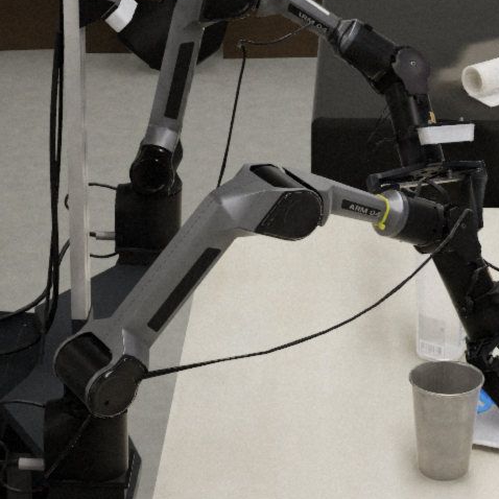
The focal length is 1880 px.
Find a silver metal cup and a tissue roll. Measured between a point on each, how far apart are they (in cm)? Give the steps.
Silver metal cup: pixel (442, 420), depth ~ 218.2 cm
Tissue roll: pixel (486, 80), depth ~ 309.0 cm
Difference in the image plane ~ 48.4 cm
Depth difference = 309.0 - 218.2 = 90.8 cm
Total distance = sqrt(difference in the image plane**2 + depth difference**2) = sqrt(48.4**2 + 90.8**2) = 102.9 cm
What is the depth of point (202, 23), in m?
2.51
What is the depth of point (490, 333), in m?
2.30
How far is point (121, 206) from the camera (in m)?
2.63
